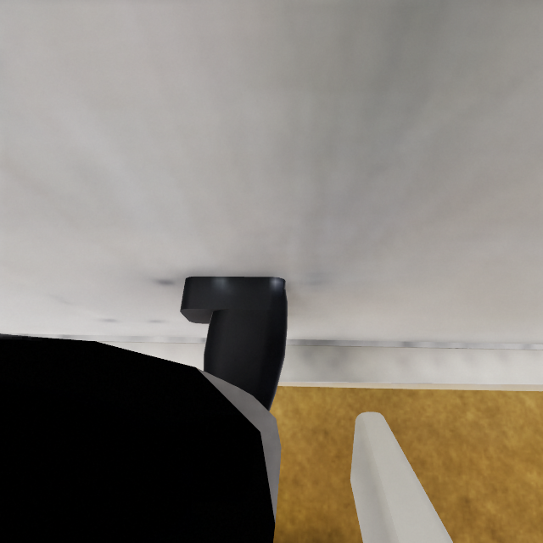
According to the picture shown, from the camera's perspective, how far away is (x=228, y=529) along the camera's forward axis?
0.09 metres

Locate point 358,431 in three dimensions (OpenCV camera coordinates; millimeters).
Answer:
(16, 30, 82)

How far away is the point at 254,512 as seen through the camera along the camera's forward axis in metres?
0.10

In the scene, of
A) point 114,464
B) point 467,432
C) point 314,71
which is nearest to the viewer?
point 314,71

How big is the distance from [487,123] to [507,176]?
17 millimetres

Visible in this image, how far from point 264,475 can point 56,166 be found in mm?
87

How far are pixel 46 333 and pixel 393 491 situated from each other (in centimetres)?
21.1

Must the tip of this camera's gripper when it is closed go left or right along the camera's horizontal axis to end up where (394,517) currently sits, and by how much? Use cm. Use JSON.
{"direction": "right", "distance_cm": 3.3}

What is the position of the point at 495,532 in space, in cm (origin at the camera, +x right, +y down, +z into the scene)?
(21.7, 25.3, 42.1)

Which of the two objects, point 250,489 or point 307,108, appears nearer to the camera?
point 307,108

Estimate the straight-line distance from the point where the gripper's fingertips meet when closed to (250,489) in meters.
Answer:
0.04

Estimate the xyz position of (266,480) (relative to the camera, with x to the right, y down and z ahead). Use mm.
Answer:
(-1, 52, 107)

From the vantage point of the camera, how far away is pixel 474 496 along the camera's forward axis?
431 mm

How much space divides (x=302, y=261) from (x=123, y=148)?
61 mm

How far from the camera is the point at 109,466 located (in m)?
0.07

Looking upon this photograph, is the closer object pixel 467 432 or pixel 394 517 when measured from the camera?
pixel 394 517

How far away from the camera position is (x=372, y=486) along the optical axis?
71 millimetres

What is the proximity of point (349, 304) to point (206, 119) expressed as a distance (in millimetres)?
111

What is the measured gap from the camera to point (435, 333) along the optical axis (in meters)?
0.21

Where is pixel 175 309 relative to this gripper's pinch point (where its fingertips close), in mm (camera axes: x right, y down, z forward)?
(-23, -21, 83)

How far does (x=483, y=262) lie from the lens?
4.58 inches

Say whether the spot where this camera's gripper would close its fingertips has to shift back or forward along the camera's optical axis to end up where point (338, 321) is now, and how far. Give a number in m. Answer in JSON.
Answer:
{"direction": "forward", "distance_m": 0.102}

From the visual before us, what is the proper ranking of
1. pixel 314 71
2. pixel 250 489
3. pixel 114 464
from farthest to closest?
pixel 250 489 > pixel 114 464 > pixel 314 71

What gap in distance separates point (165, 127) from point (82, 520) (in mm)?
59

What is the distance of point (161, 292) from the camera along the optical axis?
14.9 centimetres

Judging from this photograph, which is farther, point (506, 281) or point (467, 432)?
point (467, 432)

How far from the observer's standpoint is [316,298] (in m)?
0.15
